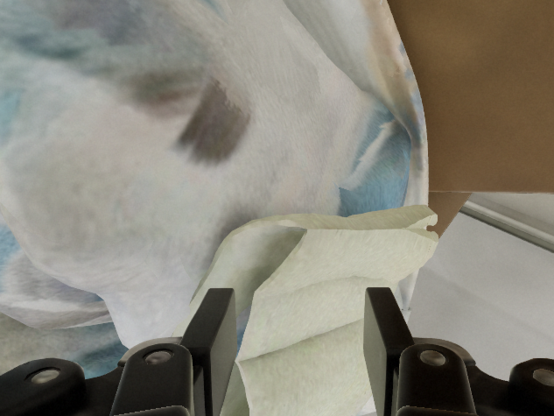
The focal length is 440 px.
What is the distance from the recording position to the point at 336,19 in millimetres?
285

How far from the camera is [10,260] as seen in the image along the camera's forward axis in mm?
175

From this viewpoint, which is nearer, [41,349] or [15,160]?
[15,160]

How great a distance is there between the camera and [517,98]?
1.063 feet

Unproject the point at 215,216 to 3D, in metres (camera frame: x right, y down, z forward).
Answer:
(-0.019, 0.003, 0.145)

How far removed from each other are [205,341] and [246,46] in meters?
0.117

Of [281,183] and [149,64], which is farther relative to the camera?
[281,183]

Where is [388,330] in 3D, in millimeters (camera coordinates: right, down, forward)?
(25, 28, 97)

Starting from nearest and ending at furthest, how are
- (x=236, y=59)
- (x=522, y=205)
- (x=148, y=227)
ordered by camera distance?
1. (x=148, y=227)
2. (x=236, y=59)
3. (x=522, y=205)

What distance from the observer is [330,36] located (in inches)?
11.97

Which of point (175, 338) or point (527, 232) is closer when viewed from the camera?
point (175, 338)

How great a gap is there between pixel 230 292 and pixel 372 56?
0.223 meters

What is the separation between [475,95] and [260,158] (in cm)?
24.1

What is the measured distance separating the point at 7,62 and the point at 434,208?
0.494 meters

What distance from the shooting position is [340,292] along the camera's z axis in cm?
20.2

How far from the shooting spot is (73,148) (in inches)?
4.38

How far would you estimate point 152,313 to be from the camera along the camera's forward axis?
0.147 meters

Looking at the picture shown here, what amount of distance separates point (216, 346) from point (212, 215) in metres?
0.053

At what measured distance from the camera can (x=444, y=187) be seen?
0.467 meters

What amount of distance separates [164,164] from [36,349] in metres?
0.187

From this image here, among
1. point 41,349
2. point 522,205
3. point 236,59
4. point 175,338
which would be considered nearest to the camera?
point 175,338

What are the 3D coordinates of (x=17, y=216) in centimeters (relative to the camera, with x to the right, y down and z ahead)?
(-6.1, 0.2, 10.8)

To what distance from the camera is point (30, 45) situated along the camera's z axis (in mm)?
110
